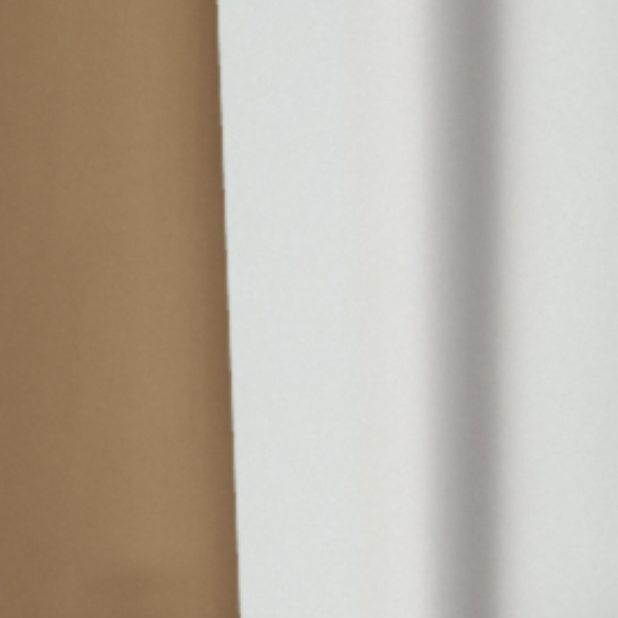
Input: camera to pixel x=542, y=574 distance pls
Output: 8.1 centimeters
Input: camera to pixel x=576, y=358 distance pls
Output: 7.8 centimeters
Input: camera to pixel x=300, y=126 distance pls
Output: 8.4 centimeters
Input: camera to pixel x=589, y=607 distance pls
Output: 8.0 centimeters
